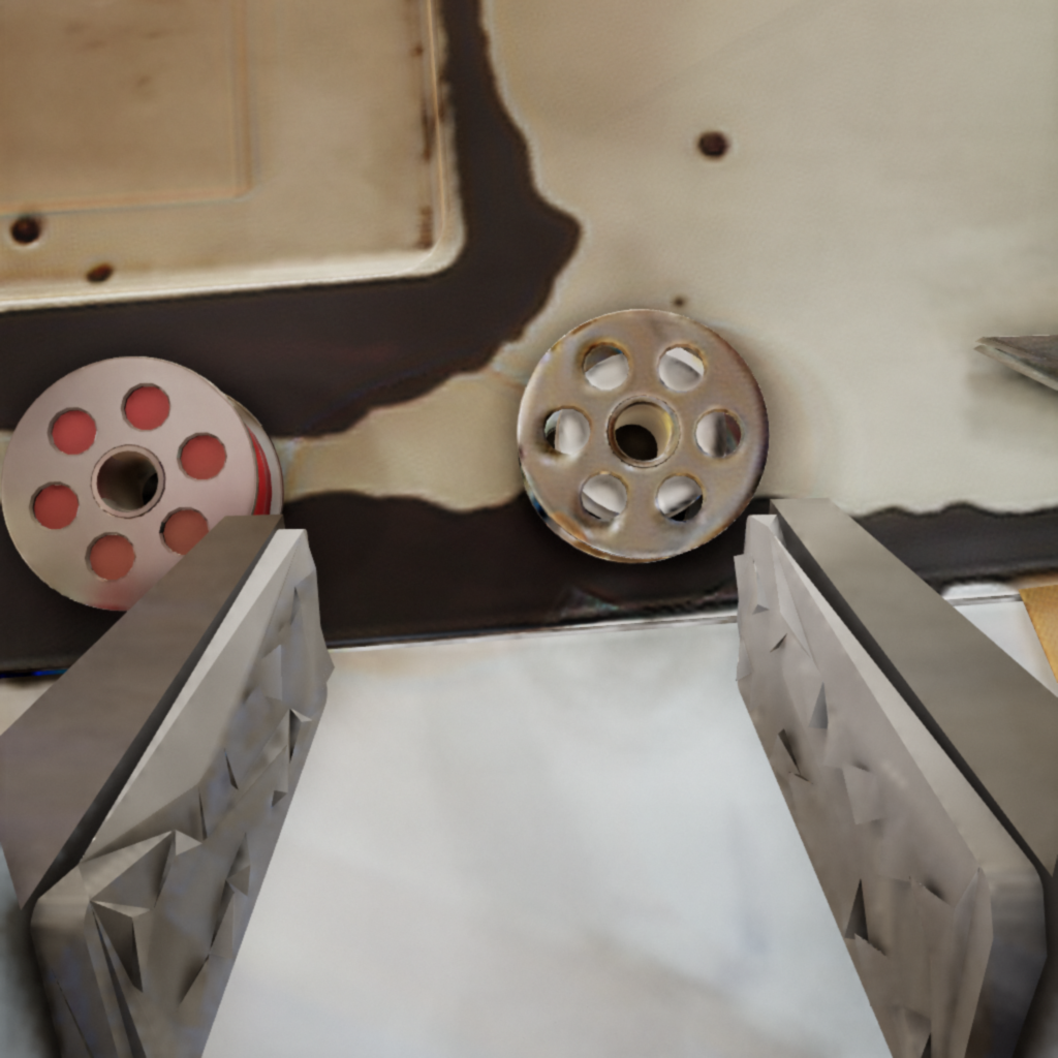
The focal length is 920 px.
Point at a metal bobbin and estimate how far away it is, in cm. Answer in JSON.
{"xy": [685, 421], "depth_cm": 9.6}
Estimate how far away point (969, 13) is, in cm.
11.2
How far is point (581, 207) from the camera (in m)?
0.11
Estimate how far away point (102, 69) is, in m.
0.12
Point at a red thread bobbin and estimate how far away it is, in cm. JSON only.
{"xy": [209, 466], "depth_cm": 9.6}
